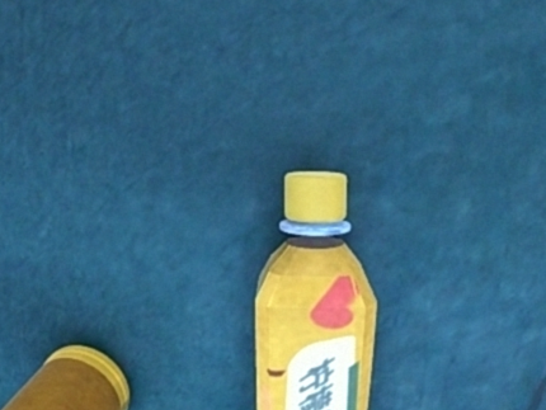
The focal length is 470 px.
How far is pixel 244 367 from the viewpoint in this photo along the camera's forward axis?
0.882 ft

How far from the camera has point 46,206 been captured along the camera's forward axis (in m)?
0.257

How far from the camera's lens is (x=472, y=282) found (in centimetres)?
25.9

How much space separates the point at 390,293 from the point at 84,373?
0.586 feet

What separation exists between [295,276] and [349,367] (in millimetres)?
50

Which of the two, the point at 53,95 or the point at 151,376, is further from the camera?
the point at 151,376

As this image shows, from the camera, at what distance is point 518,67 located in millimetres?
240

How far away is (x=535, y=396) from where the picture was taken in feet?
0.883

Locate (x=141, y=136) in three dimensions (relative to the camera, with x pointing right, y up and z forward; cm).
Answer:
(-7.1, 3.8, 25.0)

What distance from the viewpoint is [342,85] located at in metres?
0.245

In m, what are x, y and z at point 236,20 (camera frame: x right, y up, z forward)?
(-0.019, 0.099, 0.241)

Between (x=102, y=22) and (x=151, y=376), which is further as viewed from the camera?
(x=151, y=376)

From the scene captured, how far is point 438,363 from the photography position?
0.874ft

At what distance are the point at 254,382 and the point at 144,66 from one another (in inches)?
7.60

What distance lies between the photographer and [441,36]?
0.239 meters

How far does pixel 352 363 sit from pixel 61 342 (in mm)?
182

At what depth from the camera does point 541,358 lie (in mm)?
265

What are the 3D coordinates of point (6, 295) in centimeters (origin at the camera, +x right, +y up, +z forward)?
(-17.0, -5.3, 26.6)

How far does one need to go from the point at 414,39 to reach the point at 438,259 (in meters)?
0.123

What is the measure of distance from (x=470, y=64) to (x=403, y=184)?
79mm
